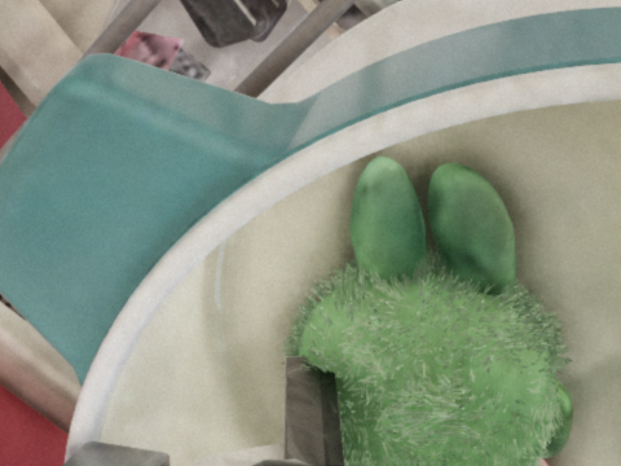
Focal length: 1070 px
Query: What is the depth value of the green toy @ (413, 439)? Round it.
Result: 6 inches
Query: depth of point (78, 251)
Round it.
Result: 4 inches
Query: how far away is point (393, 39) from the camera in this shot
Round it.
Result: 5 inches
Query: quick check: point (308, 23) or point (120, 320) closer to cam?
Result: Point (120, 320)
Query: Estimate the camera's range to point (181, 53). Round it.
Result: 23 inches
Query: What's the distance to point (558, 122) from the camera position? Round it.
Result: 6 inches
Query: Estimate the distance from the camera to point (335, 391). Round it.
Result: 6 inches
